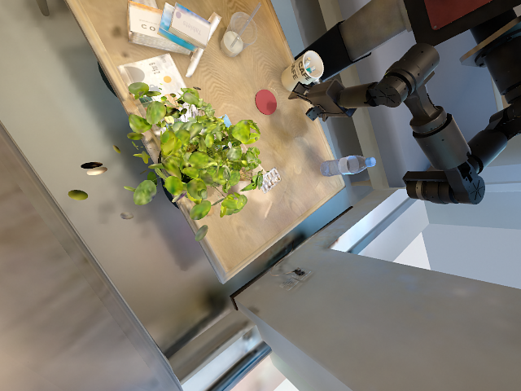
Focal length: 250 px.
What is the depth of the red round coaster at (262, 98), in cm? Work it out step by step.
Actual span ~ 8.9 cm
Edge pixels: (265, 89), (265, 114)
Span in the image = 114 - 89 = 25 px
Distance from the camera = focal length * actual span / span in the image = 250 * 8.9 / 25 = 89.0 cm
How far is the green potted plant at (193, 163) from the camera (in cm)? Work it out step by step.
Actual span ~ 31.0 cm
Edge pixels: (192, 219), (195, 86)
Span in the image = sqrt((195 - 192)**2 + (219 - 86)**2) = 133 px
Distance from the camera = focal length * actual span / span in the image = 250 * 31.0 / 133 = 58.3 cm
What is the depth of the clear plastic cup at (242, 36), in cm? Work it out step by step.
Actual span ~ 8.8 cm
Edge pixels: (226, 30), (254, 41)
Span in the image = sqrt((254 - 226)**2 + (41 - 30)**2) = 30 px
Distance from the camera = focal length * actual span / span in the image = 250 * 8.8 / 30 = 73.3 cm
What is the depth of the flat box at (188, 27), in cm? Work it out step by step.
Actual span ~ 7.3 cm
Edge pixels: (183, 39), (196, 14)
Span in the image = sqrt((196 - 183)**2 + (39 - 14)**2) = 28 px
Distance from the camera = focal length * actual span / span in the image = 250 * 7.3 / 28 = 65.2 cm
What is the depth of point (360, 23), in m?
0.892
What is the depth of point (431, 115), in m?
0.480
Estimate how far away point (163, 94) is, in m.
0.708
